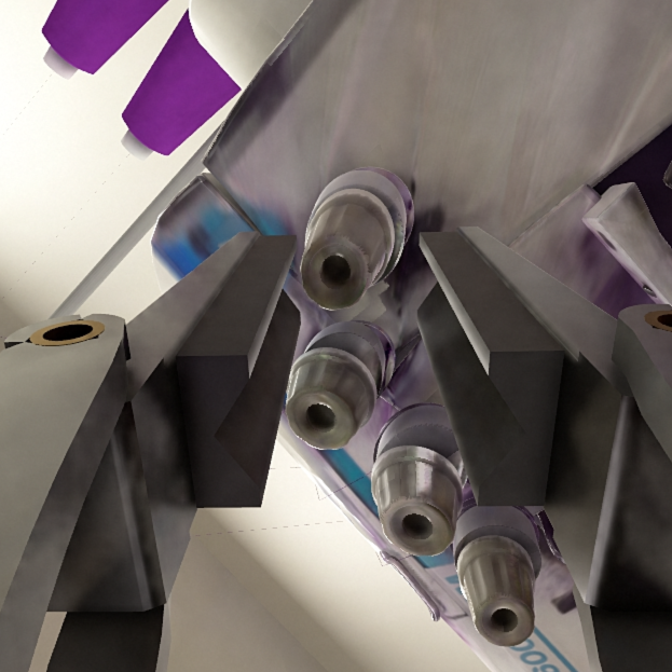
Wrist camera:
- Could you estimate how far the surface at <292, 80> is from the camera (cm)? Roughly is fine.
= 15
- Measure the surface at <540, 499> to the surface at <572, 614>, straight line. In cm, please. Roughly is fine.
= 15
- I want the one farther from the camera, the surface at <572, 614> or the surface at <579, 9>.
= surface at <572, 614>
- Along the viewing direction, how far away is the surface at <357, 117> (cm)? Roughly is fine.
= 15
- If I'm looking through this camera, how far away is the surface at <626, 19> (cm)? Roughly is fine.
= 13
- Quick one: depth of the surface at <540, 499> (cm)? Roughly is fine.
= 6
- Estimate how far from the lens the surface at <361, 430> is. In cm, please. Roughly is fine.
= 18
